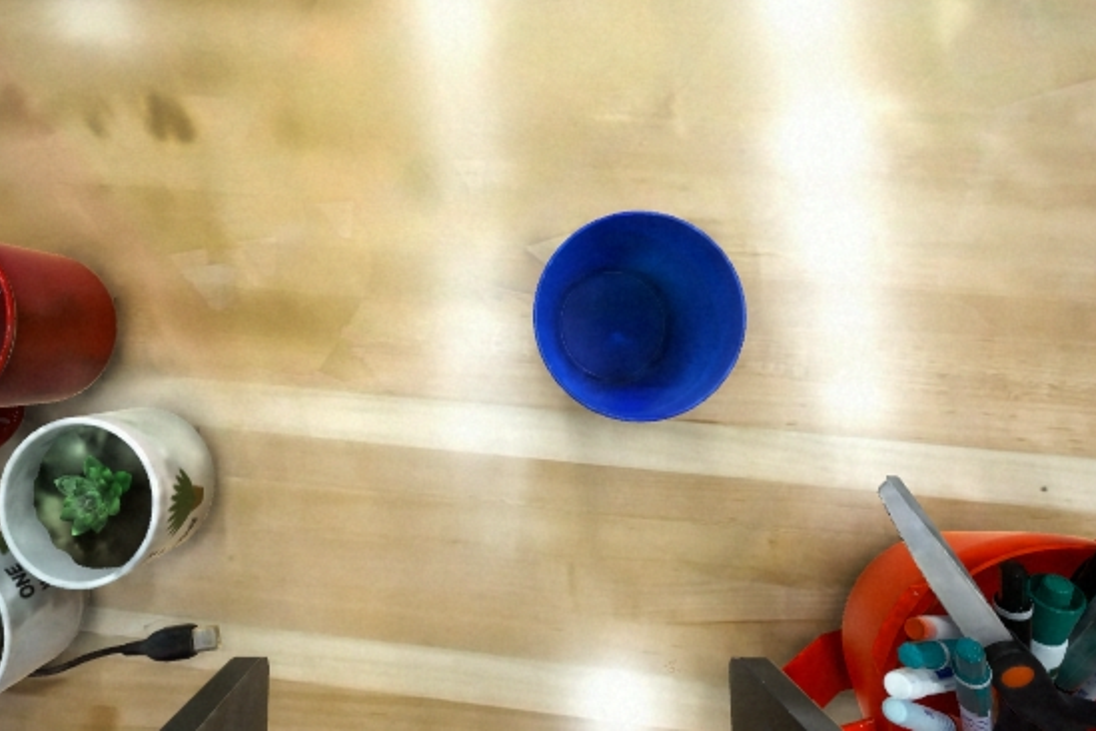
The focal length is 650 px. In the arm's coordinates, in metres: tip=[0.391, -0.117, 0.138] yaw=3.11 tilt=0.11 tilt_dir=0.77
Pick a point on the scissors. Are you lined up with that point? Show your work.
Scissors: pixel (935, 560)
Spot straight below the gripper: (526, 478)
Gap right in the image ≈ 0.148 m
Gap up in the image ≈ -0.006 m
Image right, in the arm's axes = (cos(yaw), sin(yaw)) = (cos(3.11), sin(3.11)) = (-1.000, 0.032)
Image up, in the arm's axes = (-sin(yaw), cos(yaw)) = (-0.032, -1.000)
Move = gap right * image right + gap up * image up = 0.148 * (-1.000, 0.032) + (-0.006) * (-0.032, -1.000) = (-0.148, 0.011) m
Goal = tip + move = (0.391, -0.117) + (-0.148, 0.011) = (0.243, -0.106) m
Length of the move = sqrt((-0.148)^2 + 0.011^2) = 0.148 m
Lined up (within 0.02 m)? 0.148 >= 0.02, so no
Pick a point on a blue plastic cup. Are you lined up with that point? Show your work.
Blue plastic cup: pixel (651, 276)
Spot straight below the gripper: (526, 478)
Gap right in the image ≈ 0.063 m
Gap up in the image ≈ 0.106 m
Image right, in the arm's axes = (cos(yaw), sin(yaw)) = (cos(3.11), sin(3.11)) = (-1.000, 0.032)
Image up, in the arm's axes = (-sin(yaw), cos(yaw)) = (-0.032, -1.000)
Move = gap right * image right + gap up * image up = 0.063 * (-1.000, 0.032) + 0.106 * (-0.032, -1.000) = (-0.066, -0.104) m
Goal = tip + move = (0.391, -0.117) + (-0.066, -0.104) = (0.325, -0.221) m
Length of the move = sqrt((-0.066)^2 + (-0.104)^2) = 0.123 m
Lined up (within 0.02 m)? 0.123 >= 0.02, so no
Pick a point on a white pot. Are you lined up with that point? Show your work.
White pot: pixel (114, 498)
Spot straight below the gripper: (526, 478)
Gap right in the image ≈ -0.197 m
Gap up in the image ≈ -0.003 m
Image right, in the arm's axes = (cos(yaw), sin(yaw)) = (cos(3.11), sin(3.11)) = (-1.000, 0.032)
Image up, in the arm's axes = (-sin(yaw), cos(yaw)) = (-0.032, -1.000)
Move = gap right * image right + gap up * image up = -0.197 * (-1.000, 0.032) + (-0.003) * (-0.032, -1.000) = (0.197, -0.003) m
Goal = tip + move = (0.391, -0.117) + (0.197, -0.003) = (0.588, -0.120) m
Length of the move = sqrt(0.197^2 + (-0.003)^2) = 0.197 m
Lined up (within 0.02 m)? 0.197 >= 0.02, so no
